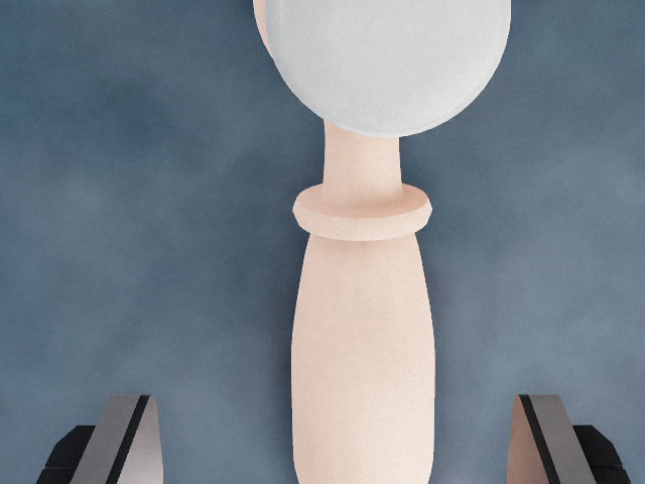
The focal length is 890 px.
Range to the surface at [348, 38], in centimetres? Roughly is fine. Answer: approximately 12 cm
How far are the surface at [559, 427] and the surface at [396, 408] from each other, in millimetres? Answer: approximately 34 mm
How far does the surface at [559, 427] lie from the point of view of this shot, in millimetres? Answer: approximately 137 mm
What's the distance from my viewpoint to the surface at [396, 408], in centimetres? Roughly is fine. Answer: approximately 16 cm
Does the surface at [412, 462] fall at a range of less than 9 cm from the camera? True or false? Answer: false
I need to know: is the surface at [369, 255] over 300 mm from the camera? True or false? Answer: false
